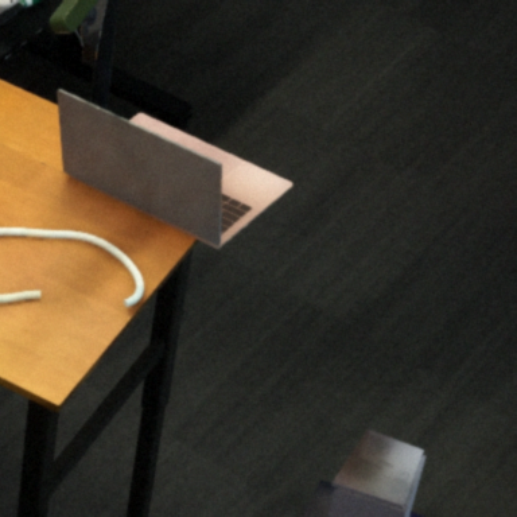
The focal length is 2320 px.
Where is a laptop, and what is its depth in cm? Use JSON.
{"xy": [160, 186], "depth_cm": 376.5}
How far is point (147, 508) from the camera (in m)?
4.46
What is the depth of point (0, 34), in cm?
430.1
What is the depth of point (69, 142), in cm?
381.5
